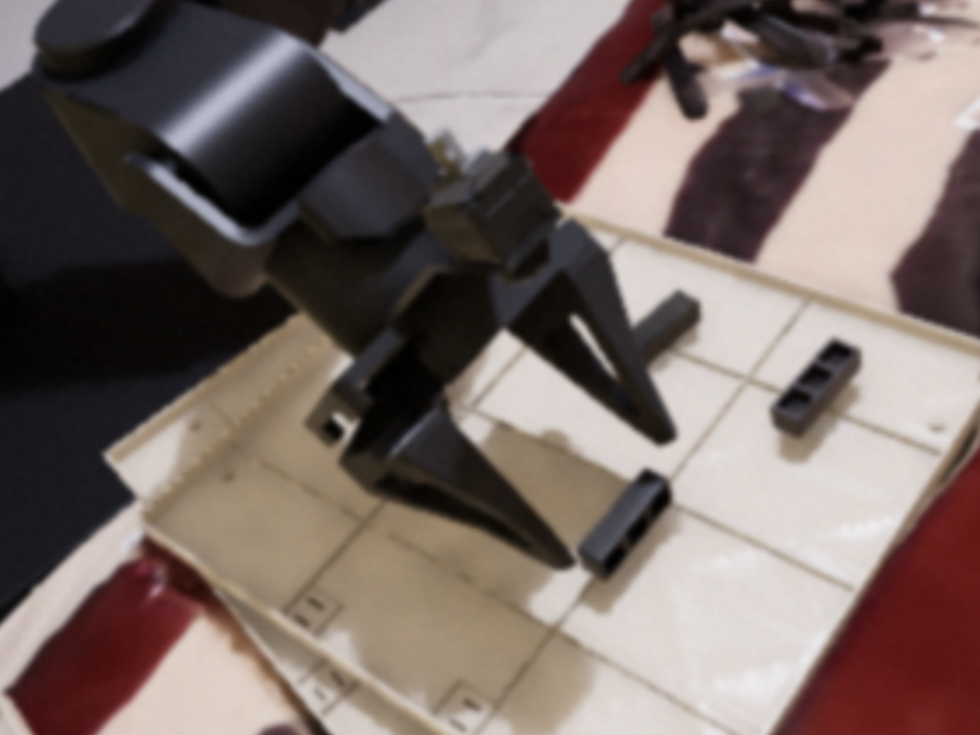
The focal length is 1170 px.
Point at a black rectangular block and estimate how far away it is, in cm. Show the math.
Position in the image: (614, 523)
Edges: (588, 569), (663, 476)
Size in pixels = √((663 - 588)² + (569 - 476)²) = 119 px
Actual size ≈ 4.5 cm
Distance from the camera = focal length · actual size / size in pixels = 1170 · 4.5 / 119 = 44.2 cm
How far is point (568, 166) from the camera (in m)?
0.631
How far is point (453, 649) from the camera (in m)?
0.437
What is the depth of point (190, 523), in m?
0.506
